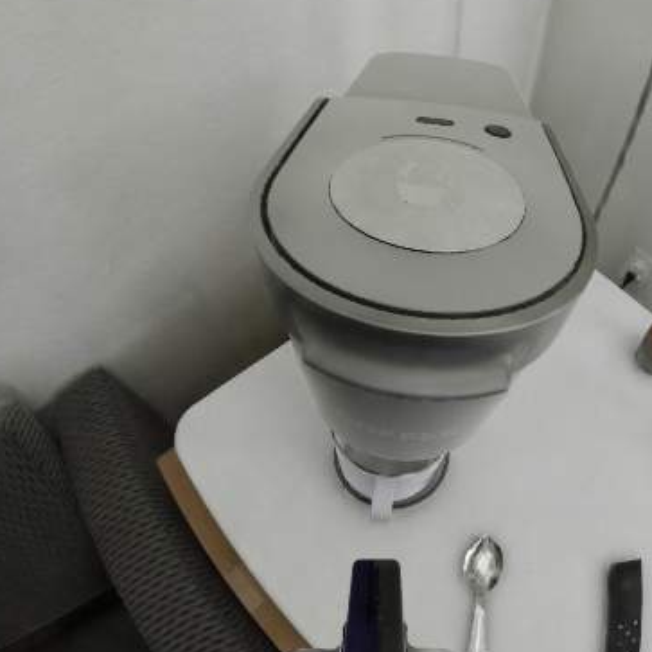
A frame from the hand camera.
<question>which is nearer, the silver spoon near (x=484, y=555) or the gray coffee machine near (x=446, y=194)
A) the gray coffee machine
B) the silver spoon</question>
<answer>A</answer>
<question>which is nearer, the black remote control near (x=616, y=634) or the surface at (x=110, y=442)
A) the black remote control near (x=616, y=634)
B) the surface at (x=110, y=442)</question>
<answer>A</answer>
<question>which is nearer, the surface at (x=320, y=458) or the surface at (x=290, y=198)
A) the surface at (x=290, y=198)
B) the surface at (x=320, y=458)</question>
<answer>A</answer>
